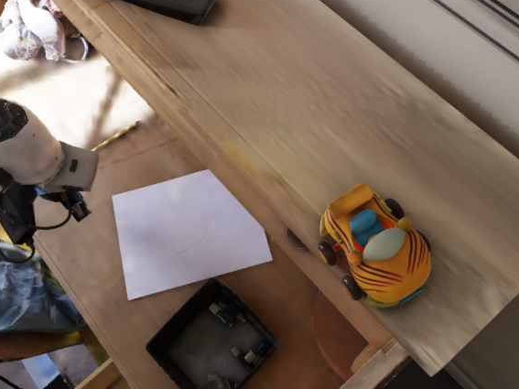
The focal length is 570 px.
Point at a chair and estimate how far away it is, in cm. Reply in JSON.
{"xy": [19, 351], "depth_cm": 109.6}
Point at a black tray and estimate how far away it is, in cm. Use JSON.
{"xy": [190, 331], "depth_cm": 101.4}
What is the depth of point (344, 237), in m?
0.571
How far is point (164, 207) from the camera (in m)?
1.120
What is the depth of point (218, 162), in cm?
73.8
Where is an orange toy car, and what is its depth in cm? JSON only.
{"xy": [378, 253], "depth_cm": 54.3}
